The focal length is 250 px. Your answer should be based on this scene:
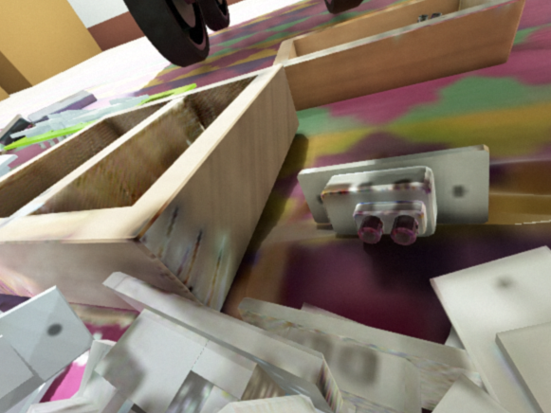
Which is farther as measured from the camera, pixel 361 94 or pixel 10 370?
pixel 361 94

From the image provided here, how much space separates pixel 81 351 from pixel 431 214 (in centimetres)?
11.2

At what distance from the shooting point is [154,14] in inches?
12.83

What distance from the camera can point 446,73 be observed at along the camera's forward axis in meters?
0.179

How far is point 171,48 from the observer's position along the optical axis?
366 mm

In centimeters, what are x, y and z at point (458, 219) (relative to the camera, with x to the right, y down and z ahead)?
(5.5, 0.4, 7.4)

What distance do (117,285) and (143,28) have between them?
15.54 inches

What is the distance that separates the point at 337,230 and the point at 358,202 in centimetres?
1.5

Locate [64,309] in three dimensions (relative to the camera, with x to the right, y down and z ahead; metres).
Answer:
(-0.065, 0.032, 0.081)

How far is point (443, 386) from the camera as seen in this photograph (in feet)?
0.164

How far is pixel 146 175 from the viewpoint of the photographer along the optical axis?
144mm

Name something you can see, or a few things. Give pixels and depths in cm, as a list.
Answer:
- white switch (407, 199): 6.8 cm

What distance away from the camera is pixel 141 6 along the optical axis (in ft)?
1.047

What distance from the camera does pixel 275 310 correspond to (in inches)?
2.52

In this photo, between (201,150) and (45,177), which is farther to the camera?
(45,177)

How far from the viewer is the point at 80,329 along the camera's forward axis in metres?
0.082

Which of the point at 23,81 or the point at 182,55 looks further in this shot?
the point at 23,81

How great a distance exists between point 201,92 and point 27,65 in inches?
71.03
